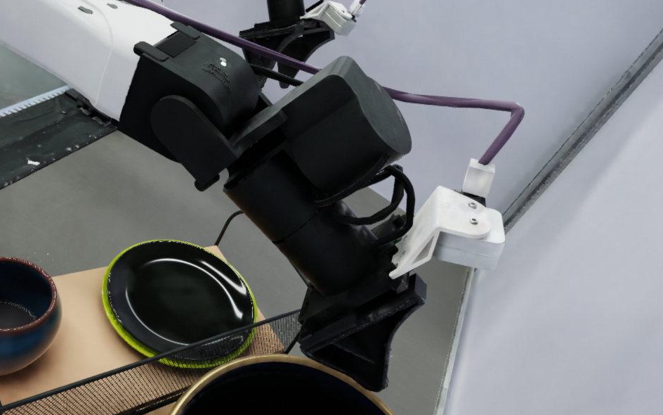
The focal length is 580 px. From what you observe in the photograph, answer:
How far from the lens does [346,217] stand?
380 millimetres

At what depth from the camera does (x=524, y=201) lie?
4.047ft

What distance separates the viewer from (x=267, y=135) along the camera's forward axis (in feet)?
1.225

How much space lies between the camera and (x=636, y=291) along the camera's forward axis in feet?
2.102

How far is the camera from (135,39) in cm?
33.8

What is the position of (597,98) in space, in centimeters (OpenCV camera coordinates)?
(50.6, -20.8, 111.0)

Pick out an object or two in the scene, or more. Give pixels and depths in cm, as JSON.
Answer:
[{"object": "blue trash bin", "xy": [242, 366], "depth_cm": 45.7}, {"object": "green plate", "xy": [130, 341], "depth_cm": 51.3}]

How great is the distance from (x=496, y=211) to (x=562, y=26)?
832 mm

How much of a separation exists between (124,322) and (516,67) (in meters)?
0.905

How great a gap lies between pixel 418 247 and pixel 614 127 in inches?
32.90

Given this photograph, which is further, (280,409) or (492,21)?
(492,21)

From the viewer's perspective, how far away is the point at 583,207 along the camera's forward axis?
944mm

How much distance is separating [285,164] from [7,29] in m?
0.189

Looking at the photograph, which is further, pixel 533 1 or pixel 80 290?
pixel 533 1

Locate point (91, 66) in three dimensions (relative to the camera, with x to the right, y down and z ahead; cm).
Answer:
(-14.4, -8.5, 34.4)

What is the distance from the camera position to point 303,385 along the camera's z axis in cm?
49.4

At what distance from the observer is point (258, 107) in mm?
407

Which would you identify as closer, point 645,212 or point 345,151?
point 345,151
